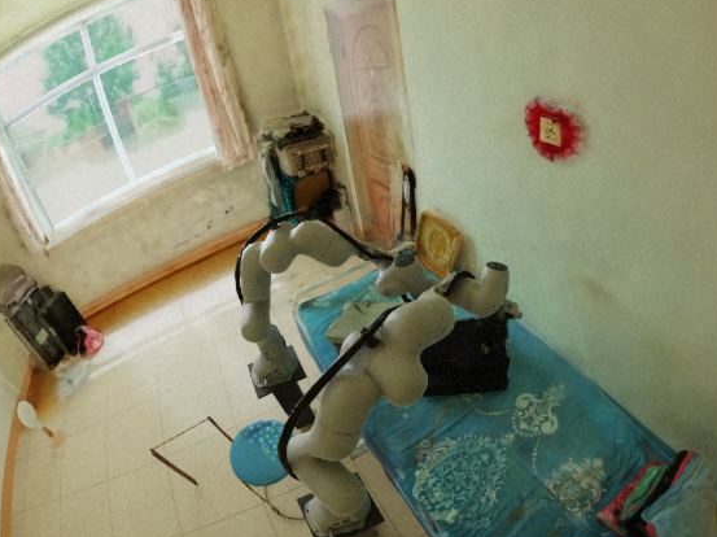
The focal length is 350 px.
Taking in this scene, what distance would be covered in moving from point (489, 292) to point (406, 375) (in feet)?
1.313

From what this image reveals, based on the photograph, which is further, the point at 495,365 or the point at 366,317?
the point at 366,317

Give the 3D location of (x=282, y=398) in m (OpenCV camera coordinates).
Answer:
(-0.360, 0.597, 1.503)

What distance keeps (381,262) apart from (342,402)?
2.126 ft

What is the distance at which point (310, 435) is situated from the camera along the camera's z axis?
719 millimetres

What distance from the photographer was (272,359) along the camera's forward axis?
1378 mm

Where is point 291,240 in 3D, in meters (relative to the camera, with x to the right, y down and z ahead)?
(-0.210, -0.087, 1.065)

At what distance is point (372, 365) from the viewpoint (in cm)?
70.2

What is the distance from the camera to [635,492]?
65.5 cm

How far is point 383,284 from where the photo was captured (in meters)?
1.153

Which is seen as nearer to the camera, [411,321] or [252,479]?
[411,321]

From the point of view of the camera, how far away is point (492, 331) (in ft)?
3.506

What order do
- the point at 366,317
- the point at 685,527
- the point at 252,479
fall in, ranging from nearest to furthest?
the point at 685,527 → the point at 252,479 → the point at 366,317

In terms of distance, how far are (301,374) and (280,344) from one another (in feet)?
0.581

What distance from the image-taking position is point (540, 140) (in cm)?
98.2

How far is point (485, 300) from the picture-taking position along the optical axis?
912 mm

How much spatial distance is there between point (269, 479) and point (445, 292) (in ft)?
2.959
